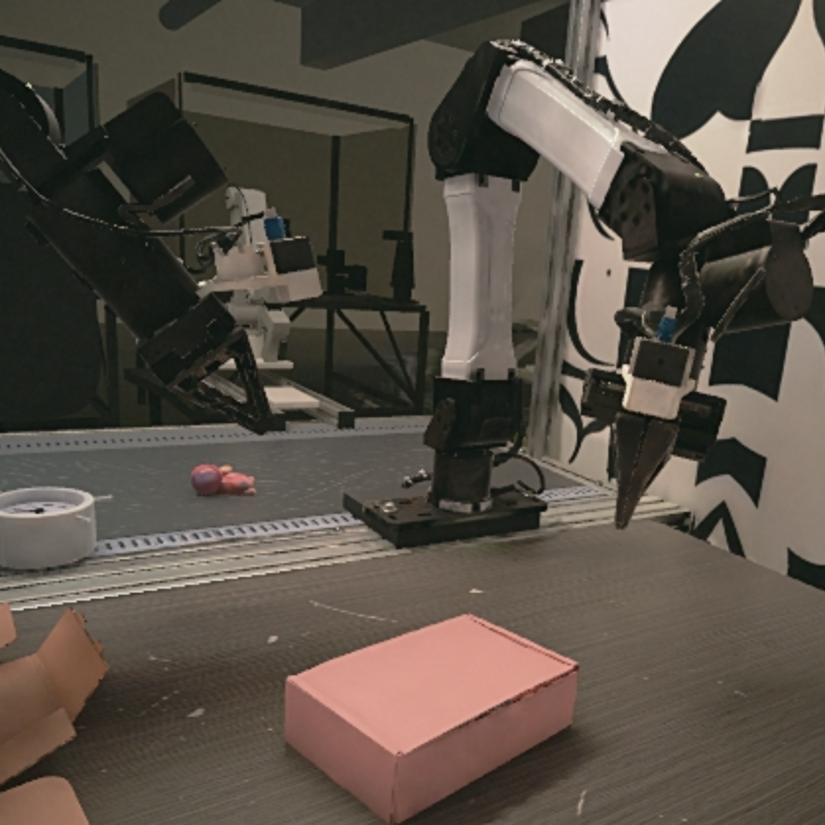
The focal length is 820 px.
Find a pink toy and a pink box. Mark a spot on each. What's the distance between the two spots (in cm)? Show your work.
Pink toy: at (205, 481), depth ≈ 90.2 cm
Pink box: at (369, 723), depth ≈ 44.3 cm
Difference in the image plane ≈ 28.9 cm
Depth difference = 90.2 − 44.3 = 45.9 cm
Distance = √(difference in the image plane² + depth difference²) = √(28.9² + 45.9²) = 54.2 cm
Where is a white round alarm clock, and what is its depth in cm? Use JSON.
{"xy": [56, 534], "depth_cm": 68.4}
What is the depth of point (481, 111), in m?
0.73
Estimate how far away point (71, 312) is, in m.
2.04
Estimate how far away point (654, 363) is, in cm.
50.1
